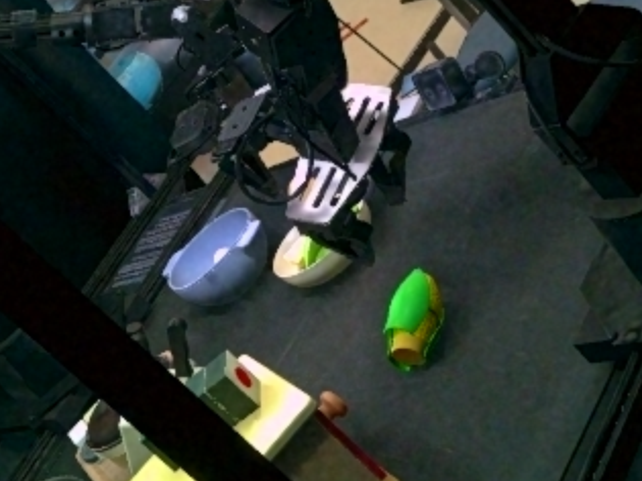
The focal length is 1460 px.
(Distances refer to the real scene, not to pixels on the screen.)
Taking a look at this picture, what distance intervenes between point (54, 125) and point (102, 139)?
71 mm

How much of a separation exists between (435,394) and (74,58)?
1.076m

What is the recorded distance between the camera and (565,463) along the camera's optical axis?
0.985 meters

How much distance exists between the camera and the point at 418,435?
1139mm

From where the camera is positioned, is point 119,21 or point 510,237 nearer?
point 510,237

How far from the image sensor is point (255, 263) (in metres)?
1.555

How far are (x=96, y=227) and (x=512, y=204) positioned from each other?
83.7cm

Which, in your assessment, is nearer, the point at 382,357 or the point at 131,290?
the point at 382,357

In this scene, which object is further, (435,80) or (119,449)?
(435,80)

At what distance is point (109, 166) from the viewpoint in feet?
6.438

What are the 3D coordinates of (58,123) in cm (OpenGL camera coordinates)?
(-35.4, 15.8, -195.8)

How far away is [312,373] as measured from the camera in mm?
1334

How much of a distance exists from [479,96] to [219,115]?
269 millimetres

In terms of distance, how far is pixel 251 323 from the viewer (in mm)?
1508

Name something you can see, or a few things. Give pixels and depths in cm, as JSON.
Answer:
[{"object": "blue-grey container", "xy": [231, 280], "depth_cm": 154.1}, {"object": "green toy husk", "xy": [406, 314], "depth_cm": 119.4}, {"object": "toy corn cob", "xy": [402, 351], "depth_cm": 119.2}]

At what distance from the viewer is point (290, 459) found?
1.061m

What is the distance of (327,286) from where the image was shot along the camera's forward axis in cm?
144.3

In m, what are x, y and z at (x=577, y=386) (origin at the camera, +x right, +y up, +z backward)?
(0.182, -0.103, -1.039)
